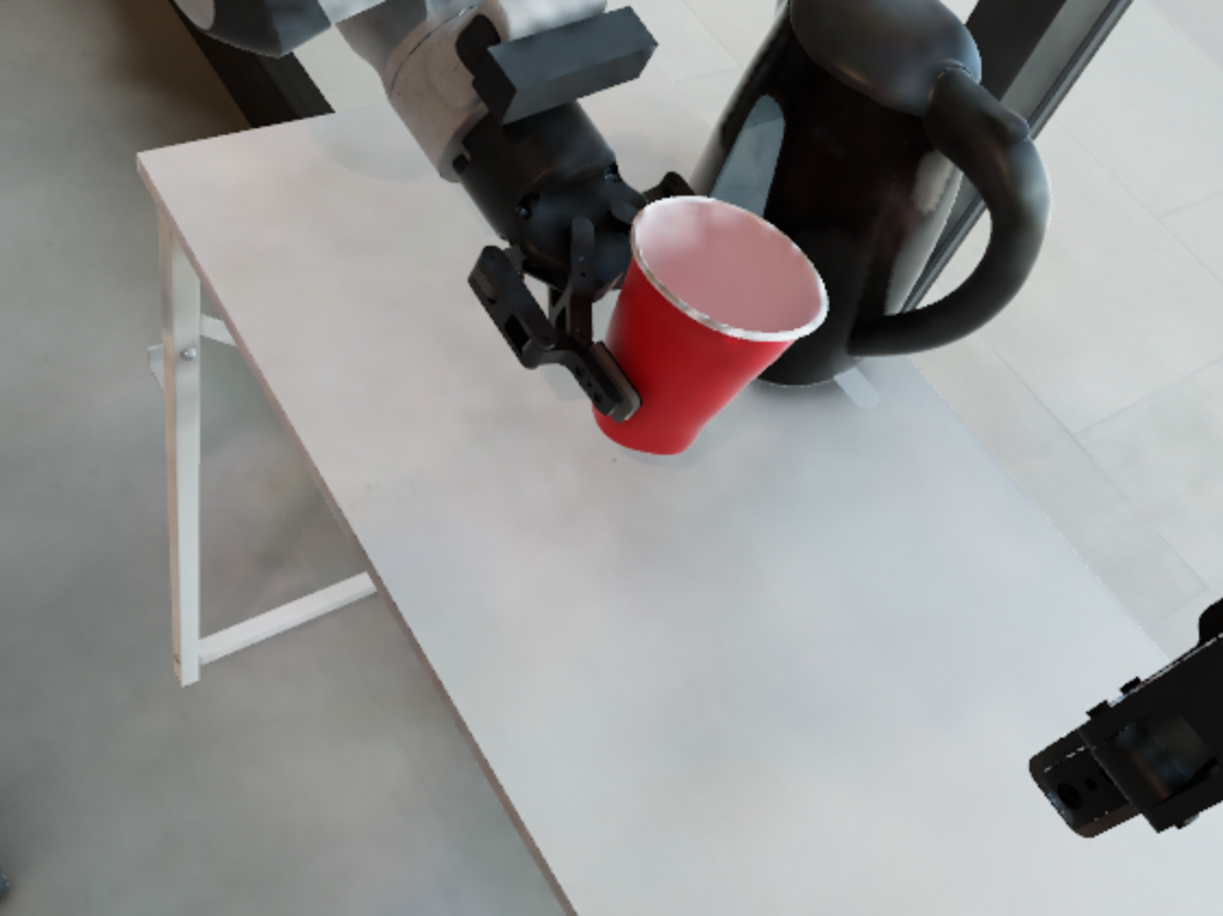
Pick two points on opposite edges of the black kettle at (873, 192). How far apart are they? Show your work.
Physical size ~ 23.0 cm
Opposite edges: (788, 387), (953, 13)
Size in the image = sqrt((953 - 788)**2 + (387 - 13)**2) = 409 px
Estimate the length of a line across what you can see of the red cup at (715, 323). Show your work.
Physical size ~ 12.7 cm
Opposite edges: (684, 449), (744, 209)
Size in the image = sqrt((744 - 684)**2 + (449 - 209)**2) = 247 px
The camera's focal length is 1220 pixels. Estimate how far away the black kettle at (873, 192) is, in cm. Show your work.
Distance = focal length * physical size / size in the image = 1220 * 23.0 / 409 = 68.6 cm
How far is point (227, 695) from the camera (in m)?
1.333
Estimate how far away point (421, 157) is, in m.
0.809
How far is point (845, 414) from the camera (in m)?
0.778
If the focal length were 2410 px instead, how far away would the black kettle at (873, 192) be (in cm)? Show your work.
Distance = focal length * physical size / size in the image = 2410 * 23.0 / 409 = 135.5 cm
